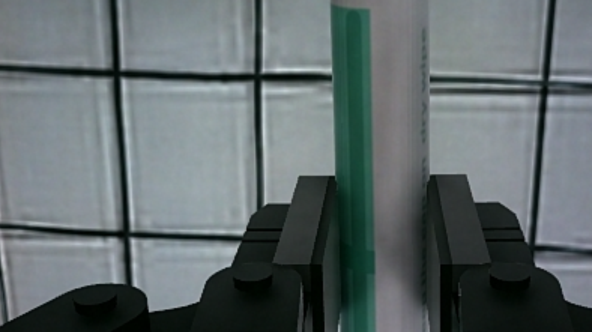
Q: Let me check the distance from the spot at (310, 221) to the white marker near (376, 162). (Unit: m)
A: Approx. 0.015 m.
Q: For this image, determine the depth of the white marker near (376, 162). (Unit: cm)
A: Approx. 14.3 cm.
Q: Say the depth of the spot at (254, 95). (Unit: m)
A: Approx. 0.246 m.
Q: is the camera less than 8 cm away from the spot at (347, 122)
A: No.
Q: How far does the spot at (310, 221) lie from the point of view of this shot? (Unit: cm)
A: Approx. 13.5 cm.
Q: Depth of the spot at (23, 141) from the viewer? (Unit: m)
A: Approx. 0.256 m.
